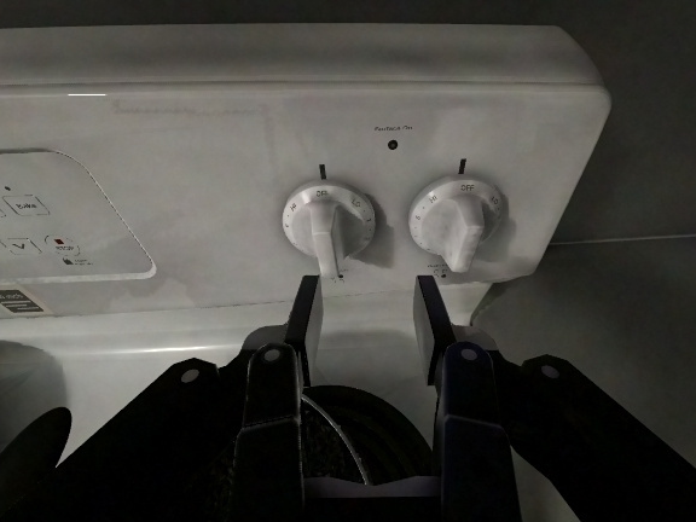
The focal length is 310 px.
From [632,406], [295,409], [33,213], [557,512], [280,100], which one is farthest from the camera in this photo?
[632,406]

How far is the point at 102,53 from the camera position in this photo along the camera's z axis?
152mm

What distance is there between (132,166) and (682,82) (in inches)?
14.49

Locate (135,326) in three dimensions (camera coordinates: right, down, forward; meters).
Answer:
(-0.226, 0.071, 0.349)

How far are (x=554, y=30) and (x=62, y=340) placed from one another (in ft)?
1.751

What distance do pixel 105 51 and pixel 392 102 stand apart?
0.138 m

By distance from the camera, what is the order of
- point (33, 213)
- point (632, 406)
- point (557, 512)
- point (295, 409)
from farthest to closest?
1. point (632, 406)
2. point (557, 512)
3. point (33, 213)
4. point (295, 409)

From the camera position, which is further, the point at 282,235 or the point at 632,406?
the point at 632,406

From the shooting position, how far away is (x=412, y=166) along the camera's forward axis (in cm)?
15.9

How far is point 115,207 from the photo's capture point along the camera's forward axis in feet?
0.597

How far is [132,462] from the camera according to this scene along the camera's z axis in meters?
0.064

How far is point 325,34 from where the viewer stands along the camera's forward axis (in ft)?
0.516

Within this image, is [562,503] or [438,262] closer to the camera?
[438,262]

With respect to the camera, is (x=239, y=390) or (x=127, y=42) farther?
(x=127, y=42)

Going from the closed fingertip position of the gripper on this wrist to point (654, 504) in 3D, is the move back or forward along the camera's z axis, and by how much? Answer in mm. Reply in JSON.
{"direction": "back", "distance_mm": 76}

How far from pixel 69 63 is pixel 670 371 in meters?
0.543

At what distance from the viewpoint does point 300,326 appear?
95 mm

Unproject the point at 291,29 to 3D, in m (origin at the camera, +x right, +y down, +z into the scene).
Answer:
(-0.028, -0.120, 0.161)

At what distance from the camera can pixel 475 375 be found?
0.241 ft

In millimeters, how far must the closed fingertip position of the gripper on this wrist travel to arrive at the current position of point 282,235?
87

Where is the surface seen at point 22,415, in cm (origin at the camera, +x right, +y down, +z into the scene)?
(-34.2, 16.3, 35.1)

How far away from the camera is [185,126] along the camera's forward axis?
0.149 m

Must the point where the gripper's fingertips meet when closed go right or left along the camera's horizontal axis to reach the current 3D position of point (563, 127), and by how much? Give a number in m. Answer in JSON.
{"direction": "right", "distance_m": 0.096}

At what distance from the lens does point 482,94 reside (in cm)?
13.5

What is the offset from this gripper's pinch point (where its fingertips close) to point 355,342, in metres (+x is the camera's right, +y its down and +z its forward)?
(0.003, 0.081, 0.231)

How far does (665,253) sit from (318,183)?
0.487 meters

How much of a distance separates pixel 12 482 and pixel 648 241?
0.670 metres
